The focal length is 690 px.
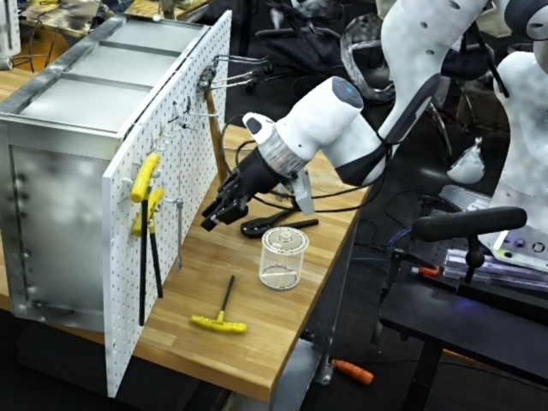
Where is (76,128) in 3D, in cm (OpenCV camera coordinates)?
(-29.1, -11.4, 101.3)

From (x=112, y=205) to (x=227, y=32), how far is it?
0.77 meters

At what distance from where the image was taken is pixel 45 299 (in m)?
1.20

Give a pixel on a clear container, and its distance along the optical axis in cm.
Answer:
(276, 242), 133.9 cm

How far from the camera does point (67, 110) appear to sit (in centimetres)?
108.0

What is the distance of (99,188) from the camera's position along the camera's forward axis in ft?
3.49

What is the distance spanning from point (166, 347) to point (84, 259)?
215mm

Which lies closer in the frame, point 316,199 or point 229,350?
point 229,350

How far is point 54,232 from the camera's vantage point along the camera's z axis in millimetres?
1121

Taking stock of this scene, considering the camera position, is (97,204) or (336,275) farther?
(336,275)

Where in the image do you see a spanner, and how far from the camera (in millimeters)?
(180,259), 1294 millimeters

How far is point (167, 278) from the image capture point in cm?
136.8

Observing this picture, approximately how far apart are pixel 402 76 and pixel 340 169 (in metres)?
0.20

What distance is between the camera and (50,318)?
120.8cm

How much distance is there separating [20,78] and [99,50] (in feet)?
2.97

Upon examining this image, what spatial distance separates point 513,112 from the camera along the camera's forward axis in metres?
1.30

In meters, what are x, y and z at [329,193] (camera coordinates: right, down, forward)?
(0.139, -0.031, 1.730)

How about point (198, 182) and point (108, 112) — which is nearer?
point (108, 112)

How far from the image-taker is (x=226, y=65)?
162.4cm
